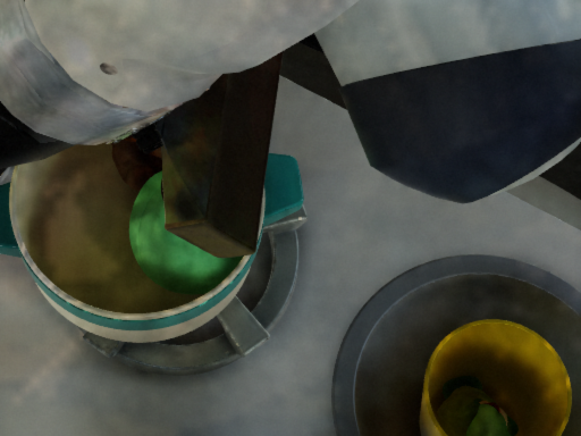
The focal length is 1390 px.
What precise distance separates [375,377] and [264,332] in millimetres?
90

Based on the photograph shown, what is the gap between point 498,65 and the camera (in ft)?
1.558

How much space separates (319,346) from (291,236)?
6.1 centimetres

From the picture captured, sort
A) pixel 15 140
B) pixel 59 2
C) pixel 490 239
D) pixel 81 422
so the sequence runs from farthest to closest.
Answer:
pixel 490 239
pixel 81 422
pixel 15 140
pixel 59 2

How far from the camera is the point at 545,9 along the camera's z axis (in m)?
0.482

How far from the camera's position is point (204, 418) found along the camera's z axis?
0.724 metres

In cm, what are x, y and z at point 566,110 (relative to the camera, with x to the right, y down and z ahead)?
(9.6, -3.7, 48.2)

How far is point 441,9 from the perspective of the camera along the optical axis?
474 mm

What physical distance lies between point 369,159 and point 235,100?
0.077 metres

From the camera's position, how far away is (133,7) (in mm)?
434

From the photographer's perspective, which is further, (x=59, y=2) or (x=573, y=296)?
(x=573, y=296)

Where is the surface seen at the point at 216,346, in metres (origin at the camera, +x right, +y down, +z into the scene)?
(-0.039, 0.067, 0.726)

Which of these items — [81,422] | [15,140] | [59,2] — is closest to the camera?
[59,2]

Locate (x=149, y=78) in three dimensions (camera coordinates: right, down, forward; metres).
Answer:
(-0.048, -0.047, 0.474)

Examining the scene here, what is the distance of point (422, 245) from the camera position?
767mm

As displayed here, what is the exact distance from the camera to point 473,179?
49.7 cm

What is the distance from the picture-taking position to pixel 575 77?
18.95 inches

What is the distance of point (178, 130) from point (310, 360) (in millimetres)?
223

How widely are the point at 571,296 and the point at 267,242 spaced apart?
0.555 feet

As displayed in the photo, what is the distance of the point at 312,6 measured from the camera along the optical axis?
1.364ft

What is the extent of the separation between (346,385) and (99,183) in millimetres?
169

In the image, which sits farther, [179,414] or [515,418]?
[515,418]

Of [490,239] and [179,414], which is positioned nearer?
[179,414]
